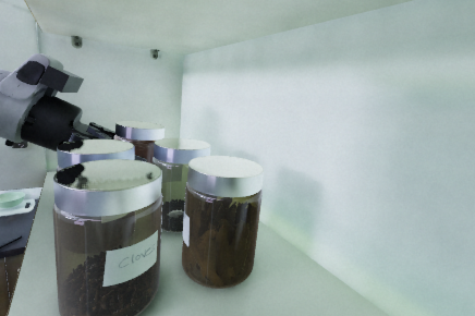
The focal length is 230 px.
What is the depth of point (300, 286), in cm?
24.0
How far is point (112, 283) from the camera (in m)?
0.169
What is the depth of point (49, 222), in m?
0.307
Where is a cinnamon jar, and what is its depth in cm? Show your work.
Location: (224, 263)
Edge pixels: (183, 233), (257, 240)
Size in pixels = sqrt((257 - 183)^2 + (240 - 233)^2) = 74 px
Actual size ≈ 7.4 cm
Depth = focal length * actual size / size in pixels = 230 * 7.4 / 74 = 23.0 cm
